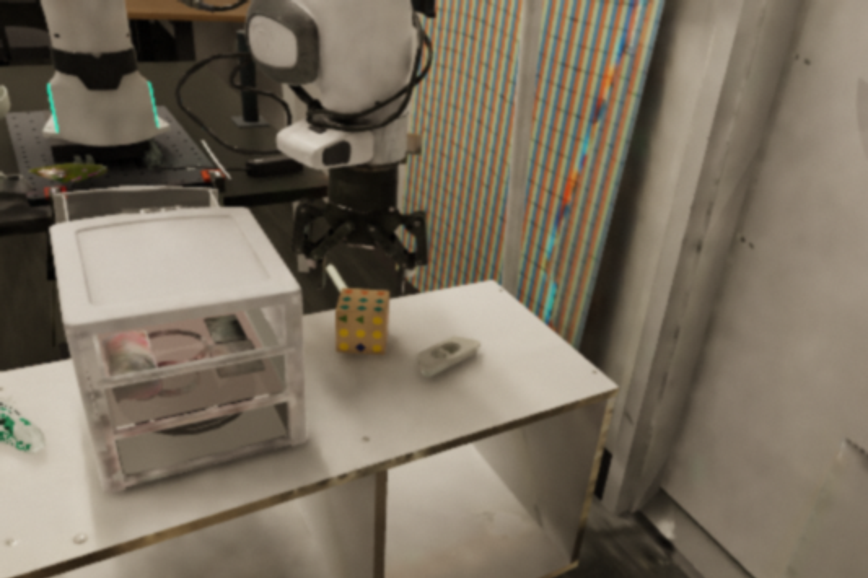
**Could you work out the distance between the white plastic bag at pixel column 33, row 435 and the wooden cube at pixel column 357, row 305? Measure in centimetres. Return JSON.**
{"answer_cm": 33.8}

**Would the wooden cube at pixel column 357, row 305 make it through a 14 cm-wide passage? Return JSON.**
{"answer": true}

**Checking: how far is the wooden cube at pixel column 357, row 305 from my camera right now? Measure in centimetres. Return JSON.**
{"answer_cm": 84.1}

